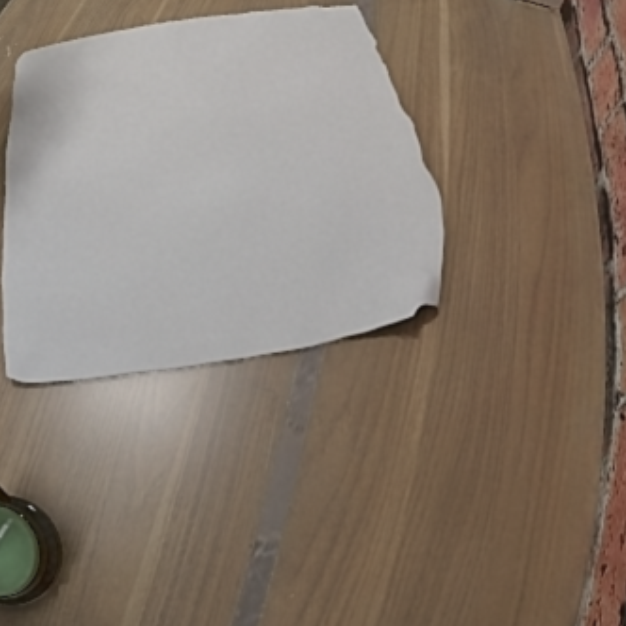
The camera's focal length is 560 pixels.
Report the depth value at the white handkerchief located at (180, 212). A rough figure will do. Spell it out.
forty-eight centimetres
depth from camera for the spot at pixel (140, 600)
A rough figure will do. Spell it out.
thirty-seven centimetres
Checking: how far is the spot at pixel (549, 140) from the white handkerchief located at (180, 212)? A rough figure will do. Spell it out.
thirty-nine centimetres
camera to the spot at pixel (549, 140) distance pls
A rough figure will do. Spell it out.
fifty-five centimetres
